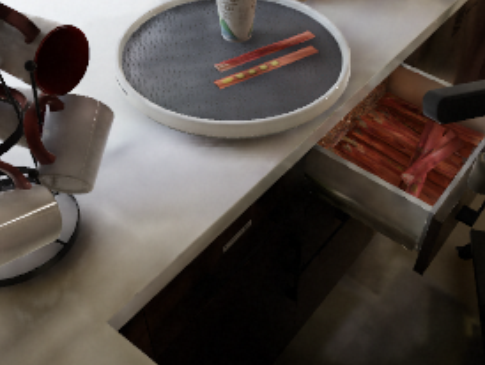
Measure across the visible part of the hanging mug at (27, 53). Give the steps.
True size: about 7.8 cm
Opposite edges: (19, 79), (40, 16)
Size in the image = sqrt((40 - 19)^2 + (79 - 16)^2) = 66 px
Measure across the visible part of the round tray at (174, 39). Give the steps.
True size: about 44.6 cm
Opposite edges: (113, 63), (350, 63)
Size in the image = 350 - 113 = 237 px
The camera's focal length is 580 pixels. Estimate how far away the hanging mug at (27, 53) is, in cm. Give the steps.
Depth = focal length * true size / size in the image = 580 * 7.8 / 66 = 68.5 cm
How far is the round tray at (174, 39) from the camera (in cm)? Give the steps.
Depth = focal length * true size / size in the image = 580 * 44.6 / 237 = 109.1 cm
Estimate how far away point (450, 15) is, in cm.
136.2
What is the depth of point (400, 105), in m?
1.27
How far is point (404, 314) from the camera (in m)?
1.72
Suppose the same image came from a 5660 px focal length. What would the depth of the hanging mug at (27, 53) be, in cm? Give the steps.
Depth = focal length * true size / size in the image = 5660 * 7.8 / 66 = 668.9 cm
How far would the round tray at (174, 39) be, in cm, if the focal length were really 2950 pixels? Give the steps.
Depth = focal length * true size / size in the image = 2950 * 44.6 / 237 = 555.1 cm
